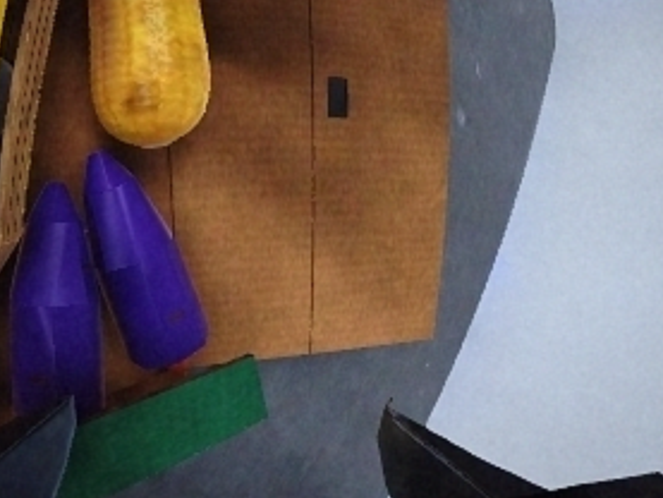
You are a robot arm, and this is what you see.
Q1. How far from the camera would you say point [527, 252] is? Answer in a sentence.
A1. Looking through the camera, point [527, 252] is about 54.0 centimeters away.

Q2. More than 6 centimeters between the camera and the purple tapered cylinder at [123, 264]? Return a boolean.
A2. true

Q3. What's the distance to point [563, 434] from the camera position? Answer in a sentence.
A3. Point [563, 434] sits 41.9 centimeters from the camera.

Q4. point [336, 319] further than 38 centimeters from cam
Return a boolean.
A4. false

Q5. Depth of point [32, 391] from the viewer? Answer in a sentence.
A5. Judging by eye, point [32, 391] is 13.6 centimeters from the camera.

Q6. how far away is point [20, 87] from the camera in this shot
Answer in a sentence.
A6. Point [20, 87] lies at roughly 10.3 centimeters from the camera.

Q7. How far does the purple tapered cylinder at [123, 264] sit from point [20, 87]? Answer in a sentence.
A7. The straight-line distance between point [20, 87] and the purple tapered cylinder at [123, 264] is 7.5 centimeters.

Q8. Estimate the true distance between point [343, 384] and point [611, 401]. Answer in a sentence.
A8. Going straight from point [343, 384] to point [611, 401] covers 28.4 centimeters.

